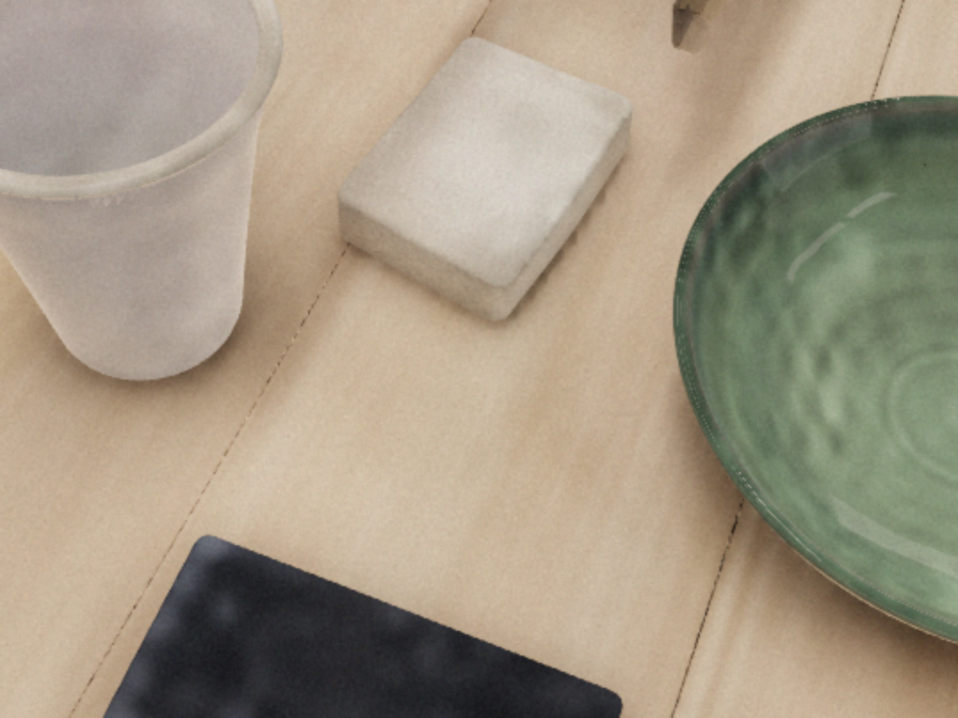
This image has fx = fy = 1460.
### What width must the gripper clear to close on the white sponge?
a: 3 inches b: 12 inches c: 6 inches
a

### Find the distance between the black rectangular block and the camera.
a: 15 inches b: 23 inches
a

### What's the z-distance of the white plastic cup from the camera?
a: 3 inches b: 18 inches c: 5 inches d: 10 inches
b

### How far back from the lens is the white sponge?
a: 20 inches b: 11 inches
a

